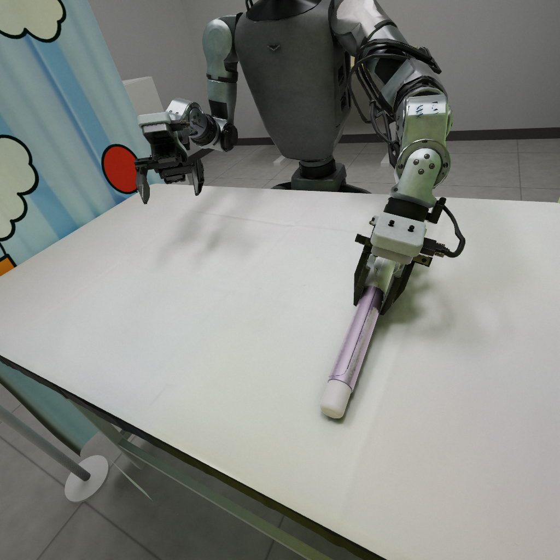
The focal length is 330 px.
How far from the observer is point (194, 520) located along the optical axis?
939mm

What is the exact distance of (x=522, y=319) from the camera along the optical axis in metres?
0.395

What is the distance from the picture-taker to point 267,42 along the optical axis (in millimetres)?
599

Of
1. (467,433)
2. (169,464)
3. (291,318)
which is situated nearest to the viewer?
(467,433)

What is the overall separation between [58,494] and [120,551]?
12.53 inches

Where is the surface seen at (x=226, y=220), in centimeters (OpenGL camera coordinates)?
(-12.1, 13.3, -73.4)

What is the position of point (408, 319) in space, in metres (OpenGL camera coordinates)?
(0.167, -0.051, -0.424)

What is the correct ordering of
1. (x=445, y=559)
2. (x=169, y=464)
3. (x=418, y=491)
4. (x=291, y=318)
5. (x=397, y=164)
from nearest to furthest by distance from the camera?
(x=445, y=559)
(x=418, y=491)
(x=397, y=164)
(x=291, y=318)
(x=169, y=464)

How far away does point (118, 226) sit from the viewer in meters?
0.810

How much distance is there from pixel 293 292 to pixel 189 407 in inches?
8.63

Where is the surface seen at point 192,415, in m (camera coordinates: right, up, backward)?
(-0.099, -0.153, -0.369)

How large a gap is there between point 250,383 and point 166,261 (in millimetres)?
350

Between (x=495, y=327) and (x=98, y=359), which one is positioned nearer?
(x=495, y=327)

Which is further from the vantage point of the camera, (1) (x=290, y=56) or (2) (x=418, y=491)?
(1) (x=290, y=56)

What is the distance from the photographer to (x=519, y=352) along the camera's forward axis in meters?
0.361

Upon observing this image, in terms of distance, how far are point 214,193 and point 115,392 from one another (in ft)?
1.940

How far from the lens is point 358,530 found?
0.264 metres

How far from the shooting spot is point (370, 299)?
40.9cm

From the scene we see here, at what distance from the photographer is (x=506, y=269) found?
1.525ft

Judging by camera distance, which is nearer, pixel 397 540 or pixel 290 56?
pixel 397 540

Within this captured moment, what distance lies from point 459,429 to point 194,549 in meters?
0.916

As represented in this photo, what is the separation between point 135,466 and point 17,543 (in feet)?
1.173

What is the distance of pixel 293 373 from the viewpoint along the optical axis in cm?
39.0
